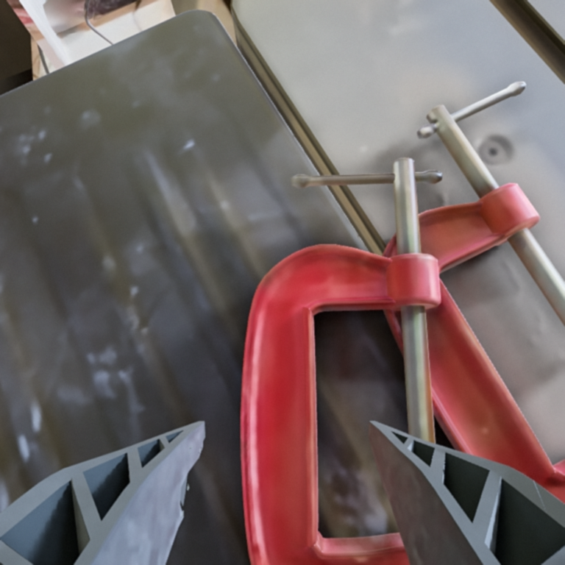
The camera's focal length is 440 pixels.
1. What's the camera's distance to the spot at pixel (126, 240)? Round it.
~0.19 meters
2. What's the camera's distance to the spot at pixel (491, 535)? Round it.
~0.07 meters
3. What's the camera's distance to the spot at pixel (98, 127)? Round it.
~0.21 meters
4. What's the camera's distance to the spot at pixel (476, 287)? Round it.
~0.18 meters
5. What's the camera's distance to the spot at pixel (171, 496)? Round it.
~0.08 meters
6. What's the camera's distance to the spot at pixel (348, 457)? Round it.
~0.16 meters
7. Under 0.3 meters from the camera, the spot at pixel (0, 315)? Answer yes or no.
Yes
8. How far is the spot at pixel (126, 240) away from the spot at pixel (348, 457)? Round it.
~0.13 meters
